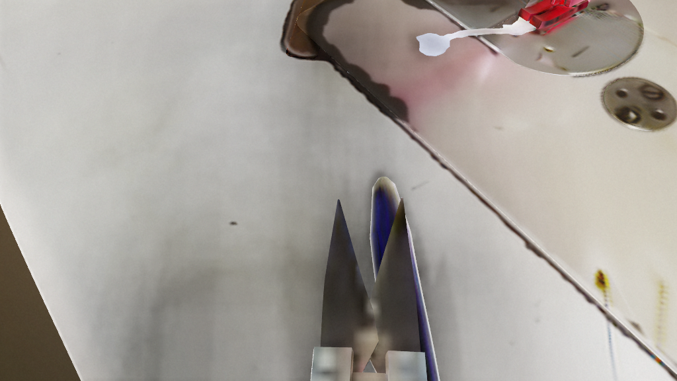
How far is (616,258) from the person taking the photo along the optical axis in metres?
0.157

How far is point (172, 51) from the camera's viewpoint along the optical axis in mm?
215

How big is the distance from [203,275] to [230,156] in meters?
0.044

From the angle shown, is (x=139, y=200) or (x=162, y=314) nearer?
(x=162, y=314)

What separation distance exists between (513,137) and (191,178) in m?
0.109

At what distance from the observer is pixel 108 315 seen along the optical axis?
0.153 meters

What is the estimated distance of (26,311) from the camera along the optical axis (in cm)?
99.9

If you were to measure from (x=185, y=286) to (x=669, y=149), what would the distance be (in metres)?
0.160

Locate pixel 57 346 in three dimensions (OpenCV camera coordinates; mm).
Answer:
(-498, 276, 959)

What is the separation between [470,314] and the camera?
0.149 metres

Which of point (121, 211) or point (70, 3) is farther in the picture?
point (70, 3)

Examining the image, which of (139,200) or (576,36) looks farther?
(576,36)

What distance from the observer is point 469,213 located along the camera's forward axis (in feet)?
0.549

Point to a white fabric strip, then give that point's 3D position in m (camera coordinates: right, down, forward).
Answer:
(426, 44), at (0.031, -0.051, 0.189)

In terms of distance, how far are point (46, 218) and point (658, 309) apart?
0.601 ft

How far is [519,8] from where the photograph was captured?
0.724ft

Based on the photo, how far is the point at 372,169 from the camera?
17.8 cm

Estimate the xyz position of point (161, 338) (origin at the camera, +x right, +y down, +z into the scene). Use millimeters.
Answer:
(-49, 41, 149)
